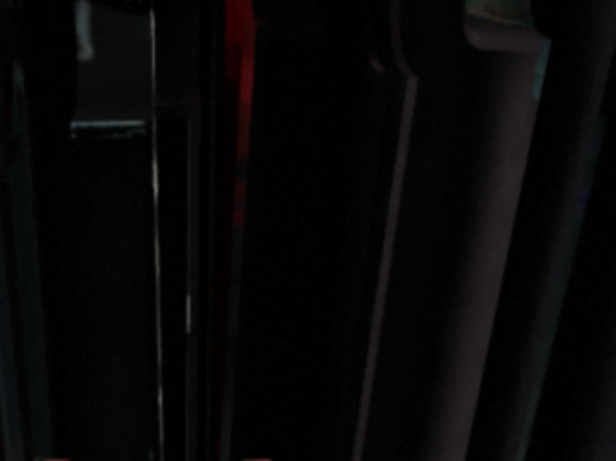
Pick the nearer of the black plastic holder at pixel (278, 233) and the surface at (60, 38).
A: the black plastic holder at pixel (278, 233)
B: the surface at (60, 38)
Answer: B
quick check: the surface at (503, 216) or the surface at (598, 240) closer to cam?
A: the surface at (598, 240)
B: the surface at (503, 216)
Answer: B
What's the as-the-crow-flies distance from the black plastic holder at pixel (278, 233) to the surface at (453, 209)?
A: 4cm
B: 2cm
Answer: A
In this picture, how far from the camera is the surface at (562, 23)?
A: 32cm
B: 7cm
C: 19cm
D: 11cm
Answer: C
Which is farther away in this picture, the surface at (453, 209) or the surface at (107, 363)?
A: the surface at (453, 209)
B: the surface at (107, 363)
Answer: A
